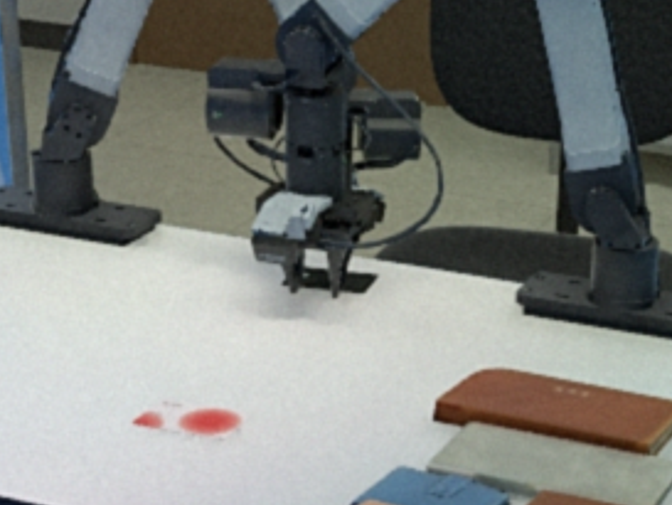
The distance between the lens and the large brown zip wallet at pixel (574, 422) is 1.60 m.
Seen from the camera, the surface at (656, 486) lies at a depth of 1.51 m.
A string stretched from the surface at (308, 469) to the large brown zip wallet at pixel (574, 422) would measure 0.22 m.
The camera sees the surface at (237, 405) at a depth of 1.69 m.
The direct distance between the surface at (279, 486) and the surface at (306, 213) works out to 0.34 m.
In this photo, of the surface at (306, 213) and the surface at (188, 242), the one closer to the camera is the surface at (306, 213).
